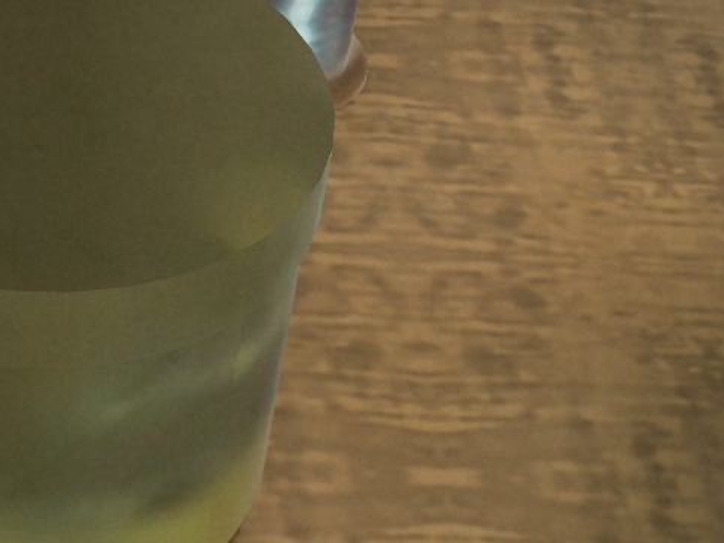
Tell me how far into the scene the surface at (237, 478) sits, measured from the camera. (Unit: centimeters) -> approximately 42.0 cm
Depth estimate for the surface at (134, 245), please. (Unit: centimeters) -> approximately 37.9 cm
Is distance camera to the surface at (219, 174) smaller than 30 cm? -> no
What is the true 3D distance from the surface at (195, 442) to the surface at (237, 478) in centimeters? -> approximately 1.8 cm
At what distance from the camera does the surface at (30, 420) appear in centimeters? -> approximately 38.7 cm
